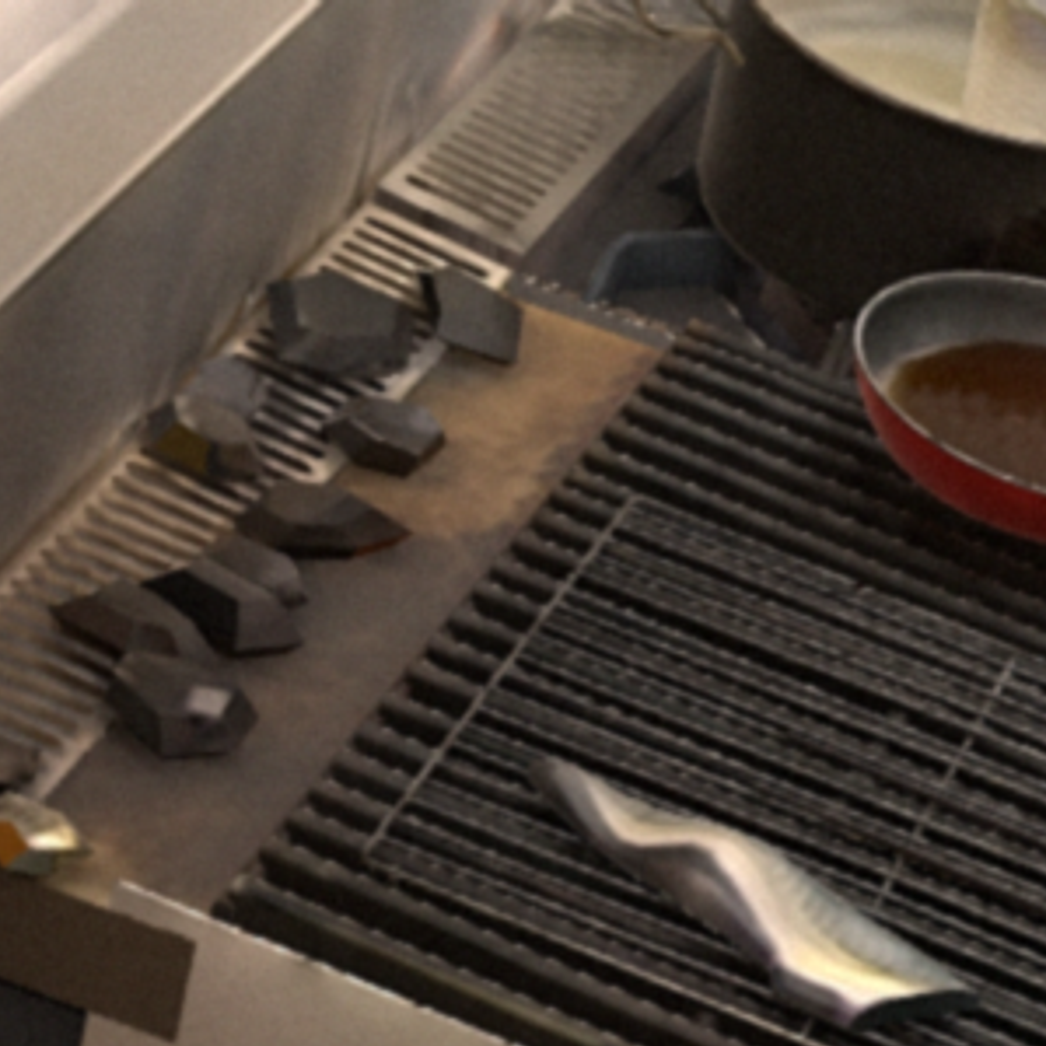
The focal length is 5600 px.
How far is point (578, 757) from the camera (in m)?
2.28
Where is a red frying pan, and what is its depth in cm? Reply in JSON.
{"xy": [970, 372], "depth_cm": 250.7}
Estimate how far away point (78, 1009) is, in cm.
217.1
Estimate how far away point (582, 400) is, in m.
2.55
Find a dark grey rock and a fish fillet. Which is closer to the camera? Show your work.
Dark grey rock: at (463, 309), depth: about 256.2 cm
Fish fillet: at (694, 855), depth: about 217.8 cm
Depths: 217.8 < 256.2
Closer: fish fillet
